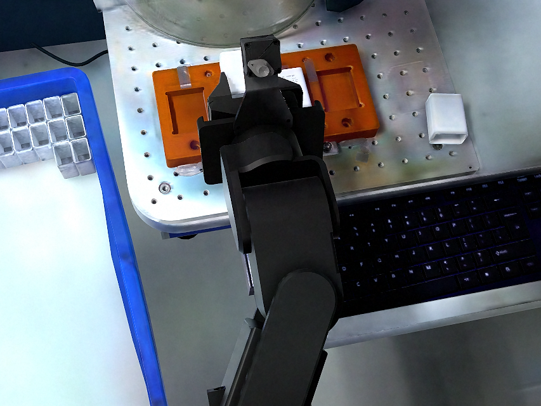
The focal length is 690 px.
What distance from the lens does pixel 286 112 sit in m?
0.536

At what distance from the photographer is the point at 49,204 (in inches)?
36.96

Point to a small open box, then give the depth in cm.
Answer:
(16, 118), 96.7 cm

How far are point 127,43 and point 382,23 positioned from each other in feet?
0.895

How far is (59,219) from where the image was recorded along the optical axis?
93.2 cm

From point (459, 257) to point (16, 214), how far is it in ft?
1.917

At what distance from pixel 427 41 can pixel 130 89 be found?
0.319 m

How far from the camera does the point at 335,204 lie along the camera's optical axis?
1.624 feet

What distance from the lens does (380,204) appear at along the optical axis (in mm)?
730

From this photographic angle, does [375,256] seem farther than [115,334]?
No

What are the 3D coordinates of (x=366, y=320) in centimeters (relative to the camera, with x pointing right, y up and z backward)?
(9.3, -11.5, -66.7)

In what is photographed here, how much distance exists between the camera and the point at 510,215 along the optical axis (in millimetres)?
732

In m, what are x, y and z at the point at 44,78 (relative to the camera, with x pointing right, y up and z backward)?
(-0.300, 0.165, -0.916)

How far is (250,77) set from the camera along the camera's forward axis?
0.510 metres

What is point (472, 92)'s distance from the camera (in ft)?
2.394

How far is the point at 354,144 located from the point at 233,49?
0.163 meters

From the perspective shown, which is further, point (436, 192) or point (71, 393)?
point (71, 393)

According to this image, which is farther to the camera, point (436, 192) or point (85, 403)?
point (85, 403)
